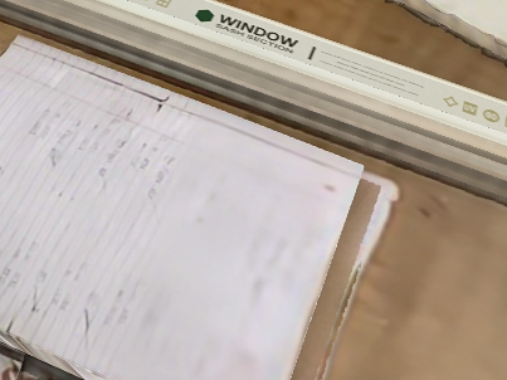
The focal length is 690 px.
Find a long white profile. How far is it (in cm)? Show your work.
Pixel: (342, 81)
Opposite edges: (224, 95), (253, 13)
Span in pixels = √((253 − 224)² + (95 − 13)²) = 87 px
Real span ≈ 7.4 cm
Depth = focal length × real span ÷ span in pixels = 690 × 7.4 ÷ 87 = 58.7 cm
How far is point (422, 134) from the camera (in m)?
0.575
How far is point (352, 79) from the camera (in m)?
0.564
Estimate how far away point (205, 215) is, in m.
0.498
